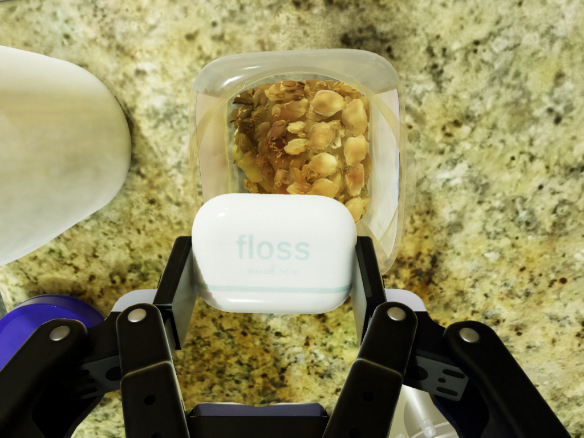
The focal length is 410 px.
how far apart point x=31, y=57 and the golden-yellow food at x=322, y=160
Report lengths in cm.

20.4cm

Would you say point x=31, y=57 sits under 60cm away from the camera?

yes

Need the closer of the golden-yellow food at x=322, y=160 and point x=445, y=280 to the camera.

the golden-yellow food at x=322, y=160

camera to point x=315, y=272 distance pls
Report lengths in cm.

14.1cm

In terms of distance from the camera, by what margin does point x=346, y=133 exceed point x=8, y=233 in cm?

8.9cm

